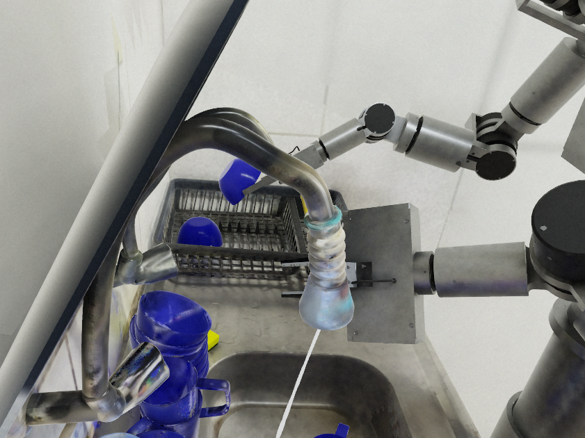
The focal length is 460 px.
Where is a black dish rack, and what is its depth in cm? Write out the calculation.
Location: (168, 206)
Opposite edges: (157, 222), (302, 233)
Span in pixels = √((302 − 157)² + (233 − 222)²) = 145 px
Physical span ≈ 31.8 cm
Distance = focal length × physical span ÷ span in pixels = 460 × 31.8 ÷ 145 = 100.9 cm
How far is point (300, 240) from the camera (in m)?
0.995
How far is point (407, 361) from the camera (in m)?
0.807
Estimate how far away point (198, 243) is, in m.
1.005
